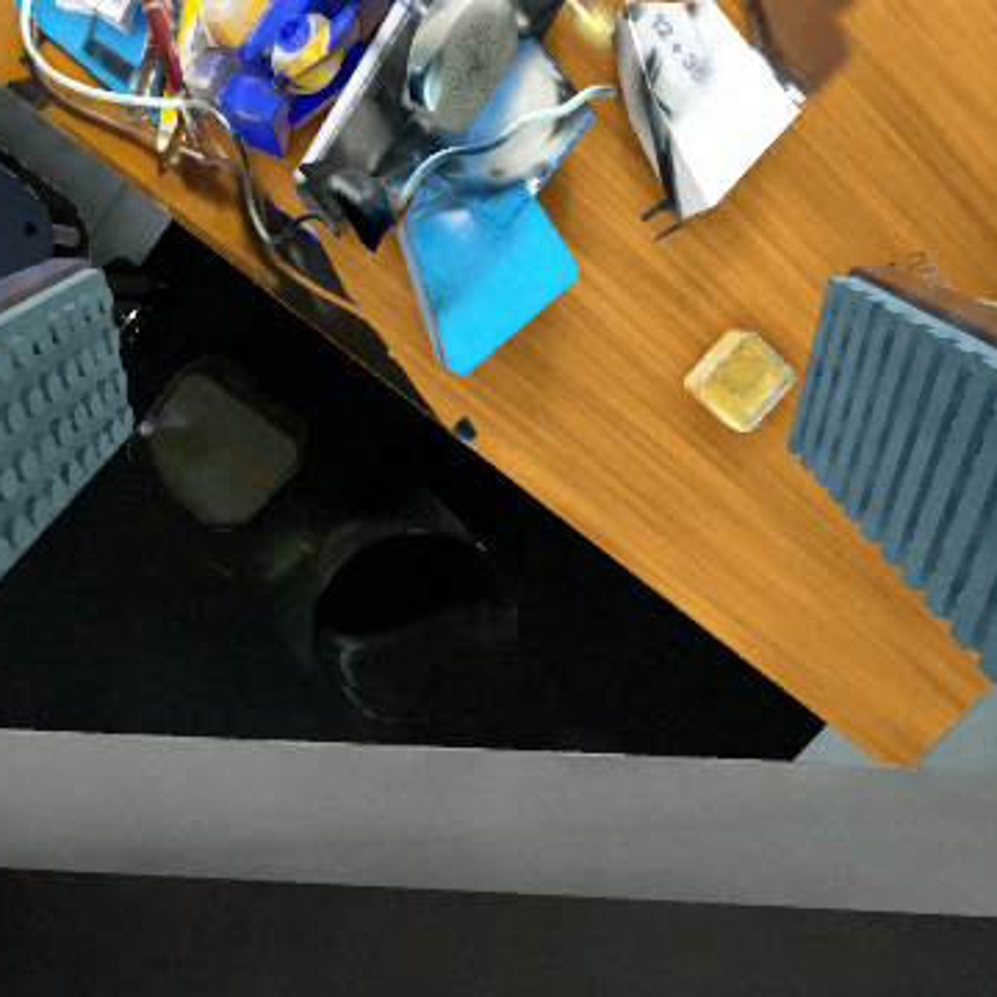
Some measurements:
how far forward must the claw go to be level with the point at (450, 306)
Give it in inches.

13.8 inches.

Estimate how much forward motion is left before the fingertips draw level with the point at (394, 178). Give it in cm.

36.2 centimetres.

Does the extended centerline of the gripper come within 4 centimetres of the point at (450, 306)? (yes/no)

No.

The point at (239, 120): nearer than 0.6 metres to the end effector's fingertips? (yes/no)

Yes.

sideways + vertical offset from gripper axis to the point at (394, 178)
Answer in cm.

Left 3.5 centimetres / down 2.0 centimetres.

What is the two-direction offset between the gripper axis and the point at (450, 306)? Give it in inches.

Left 0.1 inches / down 3.5 inches.

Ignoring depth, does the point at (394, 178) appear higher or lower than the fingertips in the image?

Higher.

